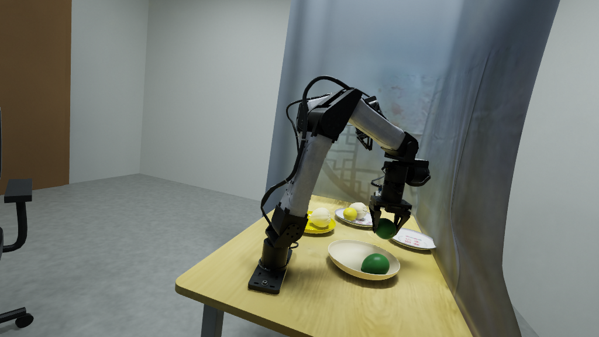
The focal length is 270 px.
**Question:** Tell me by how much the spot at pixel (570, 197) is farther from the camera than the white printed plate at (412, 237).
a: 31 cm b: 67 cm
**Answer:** b: 67 cm

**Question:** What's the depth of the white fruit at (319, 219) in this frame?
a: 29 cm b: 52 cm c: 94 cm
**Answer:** c: 94 cm

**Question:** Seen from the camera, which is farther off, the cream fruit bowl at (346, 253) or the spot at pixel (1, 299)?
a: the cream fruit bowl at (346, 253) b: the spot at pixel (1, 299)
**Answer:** b: the spot at pixel (1, 299)

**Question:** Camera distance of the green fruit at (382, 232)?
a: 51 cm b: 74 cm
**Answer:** b: 74 cm

